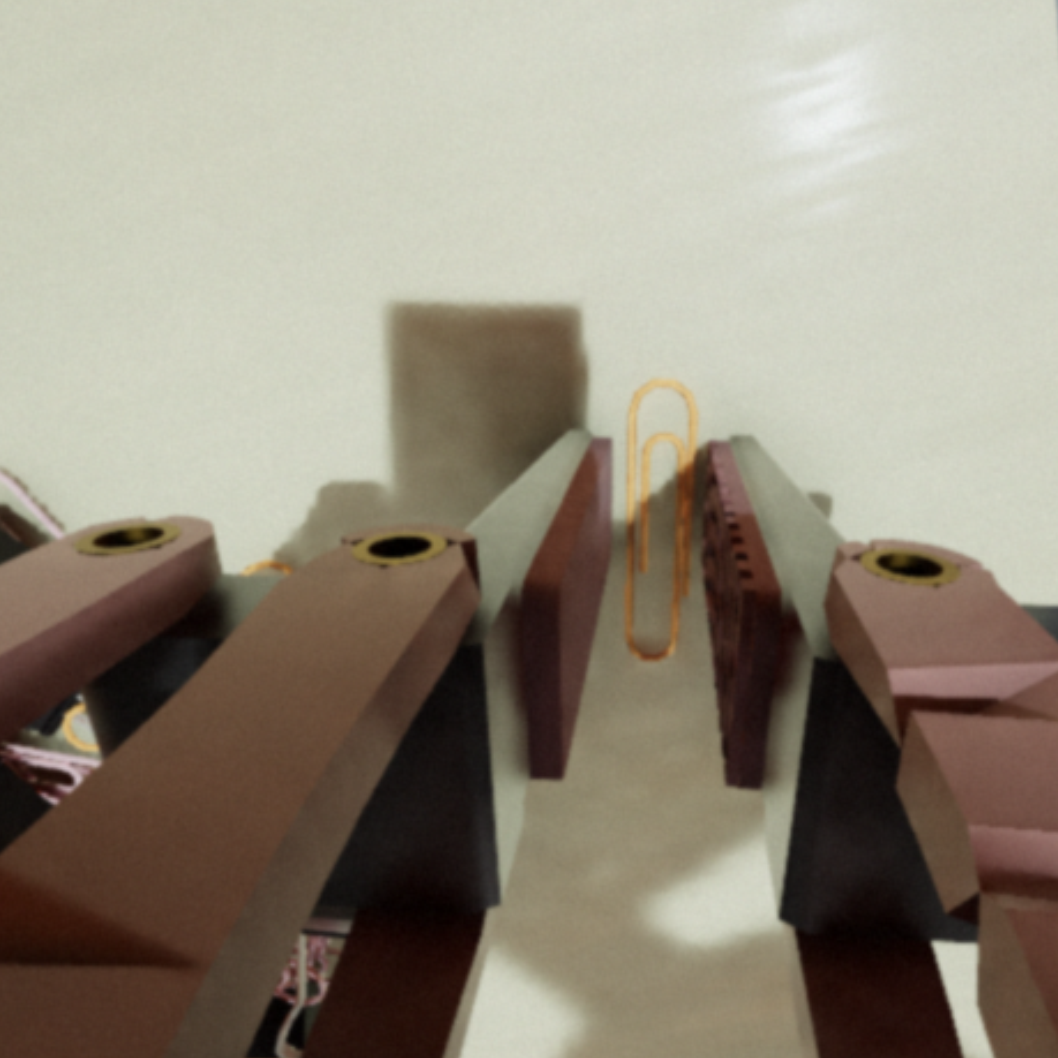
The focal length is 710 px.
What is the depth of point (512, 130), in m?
0.094
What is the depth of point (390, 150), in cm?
9.6
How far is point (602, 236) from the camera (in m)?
0.098
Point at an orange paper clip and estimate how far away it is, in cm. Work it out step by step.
Pixel: (678, 563)
Edge pixels: (627, 519), (693, 520)
Apparent size = √((693 - 627)² + (520 - 519)²) = 66 px
Real size ≈ 1.0 cm
Distance from the camera = focal length × real size / apparent size = 710 × 1.0 / 66 = 10.8 cm
